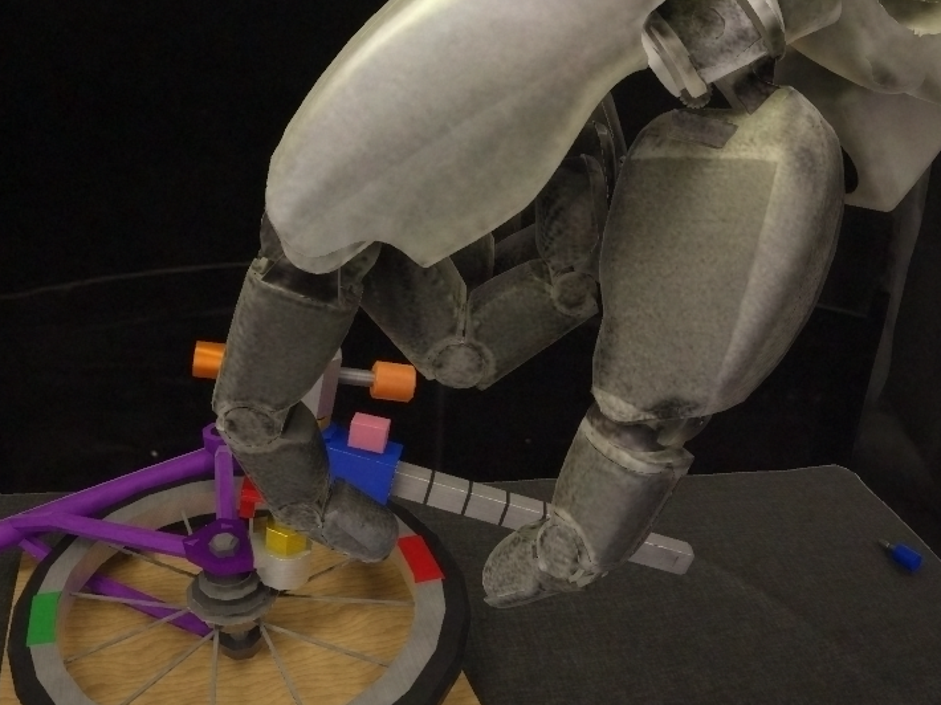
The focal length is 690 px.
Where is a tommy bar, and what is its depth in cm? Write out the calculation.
Location: (395, 386)
Edges: (339, 374), (415, 384)
Size in the image = √((415 − 339)² + (384 − 374)²) = 77 px
Physical size ≈ 3.7 cm
Distance = focal length × physical size ÷ size in the image = 690 × 3.7 ÷ 77 = 33.2 cm
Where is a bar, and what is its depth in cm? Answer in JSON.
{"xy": [436, 490], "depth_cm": 34.5}
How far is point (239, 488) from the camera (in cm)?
48.0
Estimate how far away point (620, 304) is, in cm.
11.3
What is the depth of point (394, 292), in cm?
14.1
